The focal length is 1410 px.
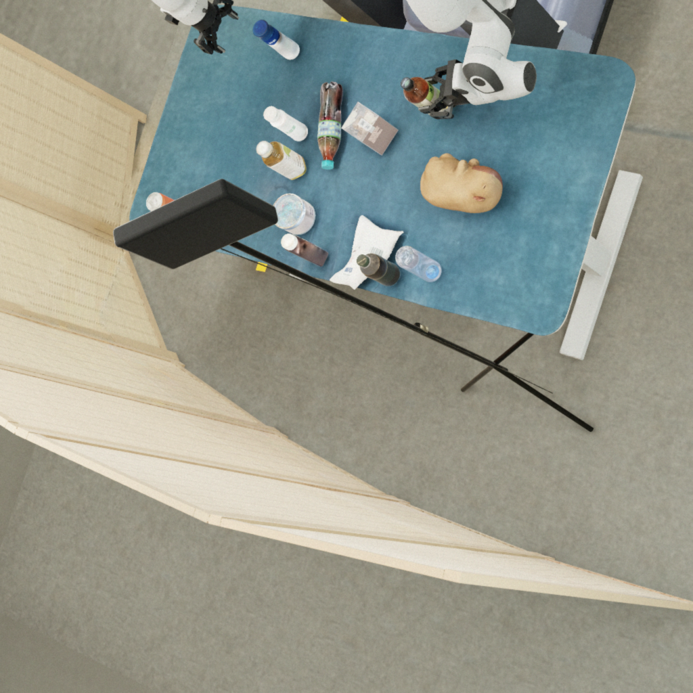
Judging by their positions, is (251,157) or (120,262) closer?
(251,157)

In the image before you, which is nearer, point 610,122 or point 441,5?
point 441,5

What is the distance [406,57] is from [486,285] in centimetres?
69.3

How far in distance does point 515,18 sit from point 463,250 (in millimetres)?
644

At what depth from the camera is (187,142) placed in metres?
4.066

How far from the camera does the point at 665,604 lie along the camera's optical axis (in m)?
3.404

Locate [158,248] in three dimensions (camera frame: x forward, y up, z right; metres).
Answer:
(2.709, 0.188, -0.361)

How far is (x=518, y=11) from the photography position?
3687 mm

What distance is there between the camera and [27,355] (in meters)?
3.747

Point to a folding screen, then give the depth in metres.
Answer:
(110, 408), 3.613 metres

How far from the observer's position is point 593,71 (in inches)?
137.52

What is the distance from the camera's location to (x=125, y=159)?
5036 millimetres

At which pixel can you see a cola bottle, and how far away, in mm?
(331, 100), 3785 mm

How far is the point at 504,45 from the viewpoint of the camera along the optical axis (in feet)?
10.859

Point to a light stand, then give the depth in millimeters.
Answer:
(222, 208), 2606 millimeters

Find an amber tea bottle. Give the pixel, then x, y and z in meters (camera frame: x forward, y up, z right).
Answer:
[287,162], at (3.757, 0.492, -0.158)

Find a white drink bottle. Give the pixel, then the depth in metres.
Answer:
[285,124], 3.776 metres

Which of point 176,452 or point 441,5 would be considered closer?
point 441,5

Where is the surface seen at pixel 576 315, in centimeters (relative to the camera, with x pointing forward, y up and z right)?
(416.1, 9.1, 68.1)

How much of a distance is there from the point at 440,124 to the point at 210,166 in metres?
0.721

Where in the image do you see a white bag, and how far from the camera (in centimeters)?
[352, 277], 366.3 centimeters

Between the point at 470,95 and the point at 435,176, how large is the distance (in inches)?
8.64

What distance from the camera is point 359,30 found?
385.3cm
